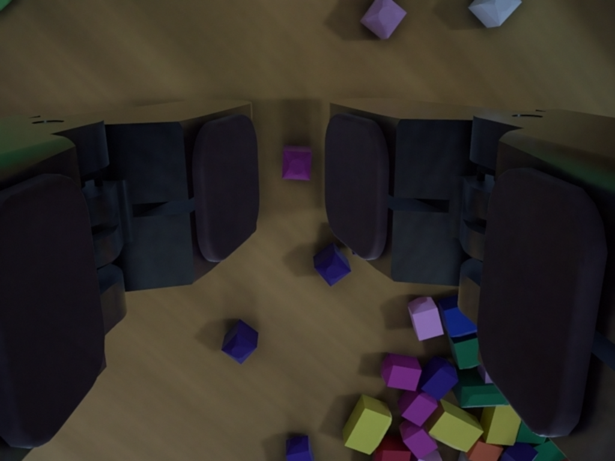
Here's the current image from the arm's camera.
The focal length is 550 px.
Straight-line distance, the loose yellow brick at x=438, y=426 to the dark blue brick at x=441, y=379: 0.7 in.
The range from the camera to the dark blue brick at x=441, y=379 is 7.1 in.
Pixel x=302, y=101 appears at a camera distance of 6.3 in.
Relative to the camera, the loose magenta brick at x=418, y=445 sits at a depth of 7.4 in.
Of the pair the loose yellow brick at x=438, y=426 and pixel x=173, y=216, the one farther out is the loose yellow brick at x=438, y=426.
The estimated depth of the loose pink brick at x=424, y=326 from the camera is 6.9 in.
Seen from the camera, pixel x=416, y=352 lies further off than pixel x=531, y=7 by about 1.3 in.
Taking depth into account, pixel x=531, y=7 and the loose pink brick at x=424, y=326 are 3.9 in apart.
